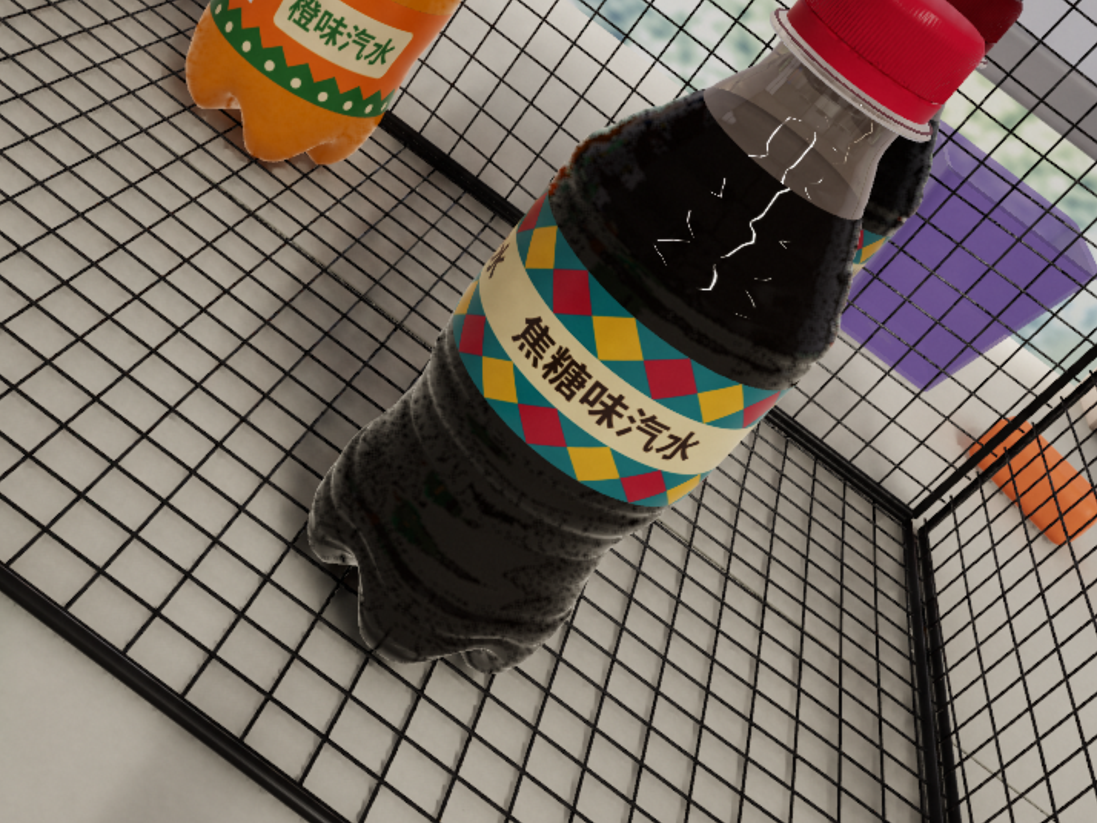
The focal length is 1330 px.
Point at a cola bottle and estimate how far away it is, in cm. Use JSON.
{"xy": [638, 315], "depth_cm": 21.5}
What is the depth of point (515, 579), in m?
0.246
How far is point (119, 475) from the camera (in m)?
0.263
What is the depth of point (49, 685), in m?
0.218
